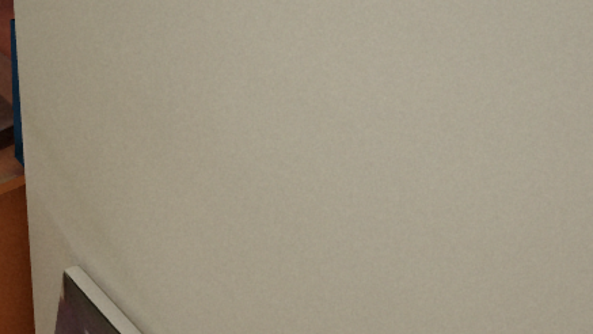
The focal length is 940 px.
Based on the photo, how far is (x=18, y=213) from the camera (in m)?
1.667

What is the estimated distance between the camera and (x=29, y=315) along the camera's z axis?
1.844 metres

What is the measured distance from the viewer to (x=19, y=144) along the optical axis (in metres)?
1.609

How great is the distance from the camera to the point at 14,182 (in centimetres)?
159.7

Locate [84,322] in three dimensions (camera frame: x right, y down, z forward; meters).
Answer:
(-0.339, 0.248, 1.514)

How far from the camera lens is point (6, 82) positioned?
1.722 meters

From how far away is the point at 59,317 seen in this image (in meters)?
1.574

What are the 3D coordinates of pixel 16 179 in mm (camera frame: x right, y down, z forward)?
(-474, 22, 1598)

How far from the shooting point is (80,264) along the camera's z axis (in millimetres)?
1544

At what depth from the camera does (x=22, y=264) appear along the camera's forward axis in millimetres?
1747

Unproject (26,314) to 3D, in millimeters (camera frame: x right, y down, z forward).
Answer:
(-524, 285, 1836)

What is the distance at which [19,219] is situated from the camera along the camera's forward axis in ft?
5.501
